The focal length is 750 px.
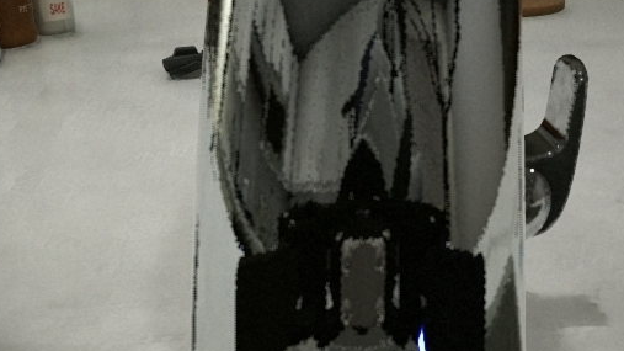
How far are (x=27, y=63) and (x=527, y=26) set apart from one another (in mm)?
616

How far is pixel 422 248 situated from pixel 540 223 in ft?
0.874

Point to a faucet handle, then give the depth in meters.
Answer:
(543, 193), 0.311 meters

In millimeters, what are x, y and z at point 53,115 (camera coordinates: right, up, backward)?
(-233, 54, -674)

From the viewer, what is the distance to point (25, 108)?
2.280 feet

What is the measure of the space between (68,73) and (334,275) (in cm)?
80.5

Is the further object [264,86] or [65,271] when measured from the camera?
[65,271]

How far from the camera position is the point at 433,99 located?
64 millimetres

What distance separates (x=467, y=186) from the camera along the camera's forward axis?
0.066 meters

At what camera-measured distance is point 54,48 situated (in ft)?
3.057

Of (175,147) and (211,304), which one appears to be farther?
(175,147)

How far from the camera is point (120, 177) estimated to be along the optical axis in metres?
0.530

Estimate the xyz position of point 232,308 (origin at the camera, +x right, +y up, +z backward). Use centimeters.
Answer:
(-0.7, -1.2, -7.0)

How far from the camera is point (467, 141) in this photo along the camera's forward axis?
0.065 meters

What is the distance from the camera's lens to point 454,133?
2.54 inches

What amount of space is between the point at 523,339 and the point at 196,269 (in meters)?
0.034

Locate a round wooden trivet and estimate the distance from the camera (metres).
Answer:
(538, 5), 1.017 metres

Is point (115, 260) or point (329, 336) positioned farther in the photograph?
point (115, 260)

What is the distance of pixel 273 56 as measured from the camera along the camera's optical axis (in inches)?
2.55
